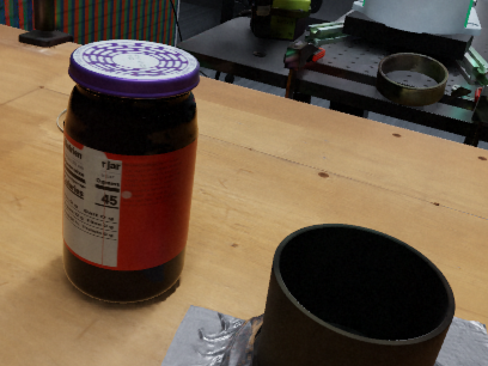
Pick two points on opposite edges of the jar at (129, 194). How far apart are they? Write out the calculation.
Real span ~ 6.8 cm
Endpoints: (62, 190), (191, 198)
Span in the image = sqrt((191 - 62)**2 + (198 - 190)**2) = 129 px
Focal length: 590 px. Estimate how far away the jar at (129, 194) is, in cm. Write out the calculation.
Depth = focal length * real span / span in the image = 590 * 6.8 / 129 = 31.1 cm
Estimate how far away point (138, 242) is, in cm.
30.4
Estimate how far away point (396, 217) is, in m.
0.441
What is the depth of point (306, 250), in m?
0.296
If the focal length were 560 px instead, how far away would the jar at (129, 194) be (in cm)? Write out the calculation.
Depth = focal length * real span / span in the image = 560 * 6.8 / 129 = 29.5 cm
